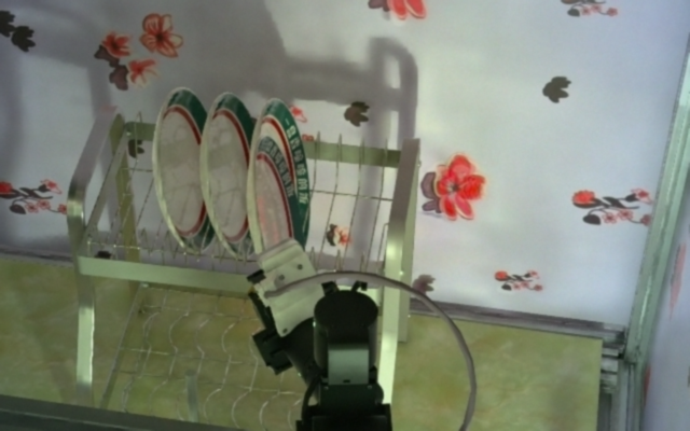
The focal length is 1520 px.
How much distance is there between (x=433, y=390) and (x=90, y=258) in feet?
1.86

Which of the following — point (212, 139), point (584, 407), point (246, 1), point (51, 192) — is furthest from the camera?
point (51, 192)

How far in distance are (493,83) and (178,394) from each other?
0.61m

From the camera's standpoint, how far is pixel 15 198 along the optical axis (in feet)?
7.36

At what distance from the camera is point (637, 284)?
6.987ft

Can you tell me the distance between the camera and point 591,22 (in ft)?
6.10

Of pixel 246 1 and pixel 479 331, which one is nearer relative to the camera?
pixel 246 1

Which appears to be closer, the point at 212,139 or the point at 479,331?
the point at 212,139

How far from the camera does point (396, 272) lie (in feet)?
5.83

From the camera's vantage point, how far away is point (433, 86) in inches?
77.58

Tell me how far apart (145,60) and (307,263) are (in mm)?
706

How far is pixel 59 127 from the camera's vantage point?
213.3cm

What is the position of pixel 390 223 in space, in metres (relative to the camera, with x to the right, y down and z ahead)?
(0.053, 0.009, 1.756)

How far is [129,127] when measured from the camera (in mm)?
1954

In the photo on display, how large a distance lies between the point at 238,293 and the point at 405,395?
0.28m

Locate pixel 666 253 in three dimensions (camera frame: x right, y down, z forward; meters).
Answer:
(0.435, 0.052, 2.052)

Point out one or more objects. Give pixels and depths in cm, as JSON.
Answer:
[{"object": "white plate", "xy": [273, 202], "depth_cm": 160.7}, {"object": "silver dish rack", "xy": [159, 277], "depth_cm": 177.6}]

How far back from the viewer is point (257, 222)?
1.48m
